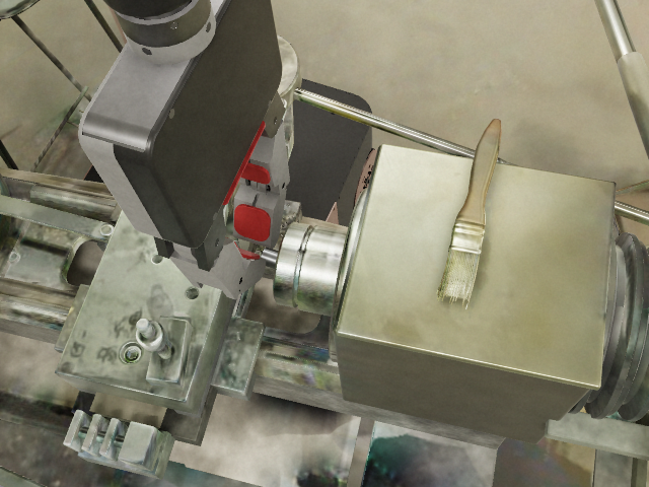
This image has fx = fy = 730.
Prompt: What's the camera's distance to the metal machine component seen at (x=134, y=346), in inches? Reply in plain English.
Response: 24 in from the camera.

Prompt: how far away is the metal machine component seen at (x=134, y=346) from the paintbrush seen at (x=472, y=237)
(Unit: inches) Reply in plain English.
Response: The distance is about 11 in.

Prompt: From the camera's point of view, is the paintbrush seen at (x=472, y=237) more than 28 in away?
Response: no

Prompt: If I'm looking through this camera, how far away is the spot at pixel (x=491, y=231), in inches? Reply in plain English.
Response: About 20 in from the camera.

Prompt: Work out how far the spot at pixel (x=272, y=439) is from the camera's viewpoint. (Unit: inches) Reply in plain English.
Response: Maybe 30 in.

